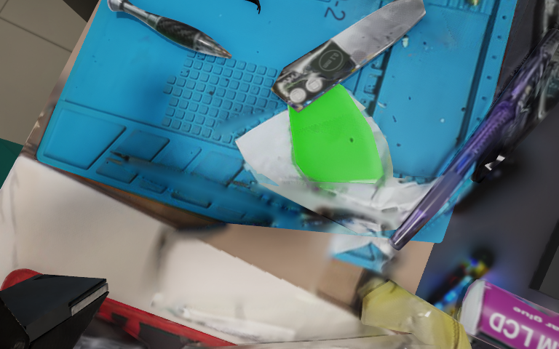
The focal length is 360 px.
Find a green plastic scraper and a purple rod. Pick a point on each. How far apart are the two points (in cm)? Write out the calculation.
Green plastic scraper: at (331, 142), depth ≈ 23.8 cm
Purple rod: at (528, 83), depth ≈ 22.8 cm
Difference in the image plane ≈ 12.9 cm
Depth difference = 23.8 - 22.8 = 1.0 cm
Distance = sqrt(difference in the image plane^2 + depth difference^2) = sqrt(12.9^2 + 1.0^2) = 12.9 cm
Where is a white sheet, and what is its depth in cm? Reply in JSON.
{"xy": [271, 139], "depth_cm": 24.7}
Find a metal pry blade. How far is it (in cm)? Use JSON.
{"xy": [354, 49], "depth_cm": 24.9}
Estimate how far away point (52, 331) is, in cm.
10.8
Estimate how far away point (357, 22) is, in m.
0.26
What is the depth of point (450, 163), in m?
0.23
